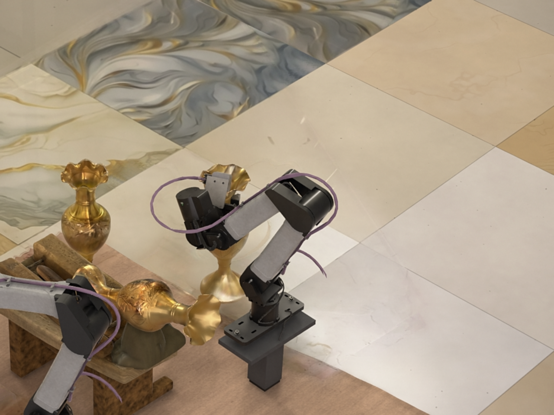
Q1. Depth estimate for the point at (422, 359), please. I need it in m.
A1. about 4.54 metres

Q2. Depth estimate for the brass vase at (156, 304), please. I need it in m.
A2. about 4.03 metres

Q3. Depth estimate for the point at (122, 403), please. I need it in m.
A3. about 4.28 metres

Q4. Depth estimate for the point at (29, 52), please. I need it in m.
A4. about 5.54 metres

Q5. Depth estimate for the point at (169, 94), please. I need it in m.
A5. about 5.40 metres

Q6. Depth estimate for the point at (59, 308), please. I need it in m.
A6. about 3.67 metres

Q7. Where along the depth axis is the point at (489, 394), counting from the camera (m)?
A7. about 4.45 metres

